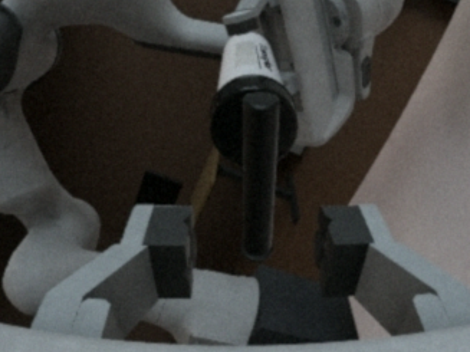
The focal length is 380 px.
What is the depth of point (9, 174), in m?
0.47
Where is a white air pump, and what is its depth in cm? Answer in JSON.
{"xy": [259, 94], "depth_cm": 11.4}
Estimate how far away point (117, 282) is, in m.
0.07
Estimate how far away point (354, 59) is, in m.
0.34
